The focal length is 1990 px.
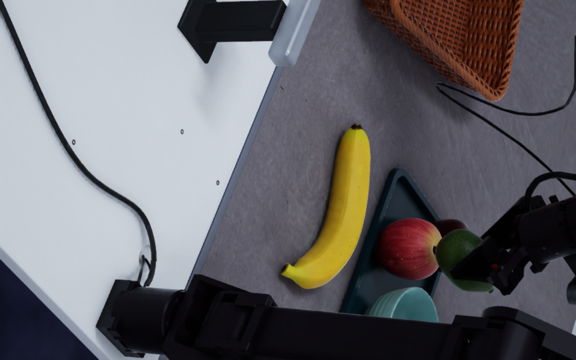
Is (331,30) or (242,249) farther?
(331,30)

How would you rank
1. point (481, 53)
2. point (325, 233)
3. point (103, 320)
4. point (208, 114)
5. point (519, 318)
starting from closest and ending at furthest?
point (519, 318)
point (103, 320)
point (208, 114)
point (325, 233)
point (481, 53)

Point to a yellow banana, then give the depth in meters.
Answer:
[342,198], 2.141 meters

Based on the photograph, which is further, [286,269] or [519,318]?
[286,269]

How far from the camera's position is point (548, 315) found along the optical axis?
8.644ft

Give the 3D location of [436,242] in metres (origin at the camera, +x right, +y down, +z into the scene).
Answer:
(0.165, 0.069, 2.216)

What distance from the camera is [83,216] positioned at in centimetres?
180.8

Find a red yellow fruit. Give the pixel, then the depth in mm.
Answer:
(409, 247), 2197 mm

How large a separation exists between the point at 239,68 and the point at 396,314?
39.5cm

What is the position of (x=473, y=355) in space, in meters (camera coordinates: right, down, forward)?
(0.155, 0.147, 1.656)

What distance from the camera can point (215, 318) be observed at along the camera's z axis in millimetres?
1790

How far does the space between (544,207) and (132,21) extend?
1.675 ft

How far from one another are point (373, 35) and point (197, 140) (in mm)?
359

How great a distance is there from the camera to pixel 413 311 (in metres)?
2.249

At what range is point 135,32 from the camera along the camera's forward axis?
1.867 meters

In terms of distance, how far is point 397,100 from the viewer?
90.00 inches

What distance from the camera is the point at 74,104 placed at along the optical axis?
1.794m

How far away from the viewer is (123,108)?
1855 mm

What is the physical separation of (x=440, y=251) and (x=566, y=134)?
571 millimetres
